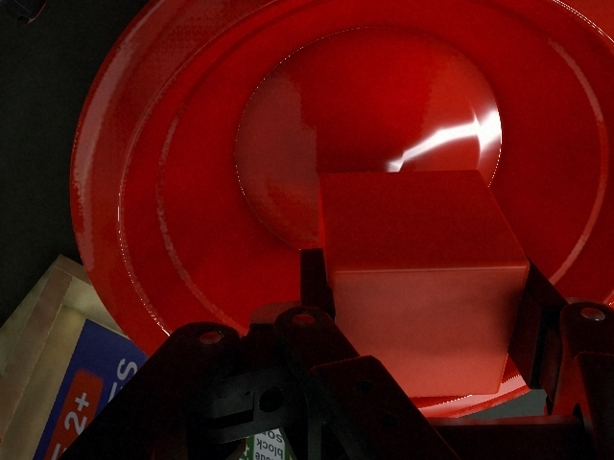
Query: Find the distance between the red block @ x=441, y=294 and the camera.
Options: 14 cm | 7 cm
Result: 14 cm
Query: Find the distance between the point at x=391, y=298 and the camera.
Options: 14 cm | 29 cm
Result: 14 cm
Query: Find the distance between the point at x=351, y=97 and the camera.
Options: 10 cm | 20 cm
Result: 20 cm
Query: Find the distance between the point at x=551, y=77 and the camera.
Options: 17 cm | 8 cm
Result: 17 cm
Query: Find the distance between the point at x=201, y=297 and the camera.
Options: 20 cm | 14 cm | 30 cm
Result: 20 cm
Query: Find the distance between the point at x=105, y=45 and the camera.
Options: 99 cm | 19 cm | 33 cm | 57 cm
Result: 19 cm
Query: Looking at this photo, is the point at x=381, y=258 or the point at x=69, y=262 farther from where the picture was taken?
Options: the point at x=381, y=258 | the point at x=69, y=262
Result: the point at x=69, y=262
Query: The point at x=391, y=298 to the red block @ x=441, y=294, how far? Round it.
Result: 1 cm
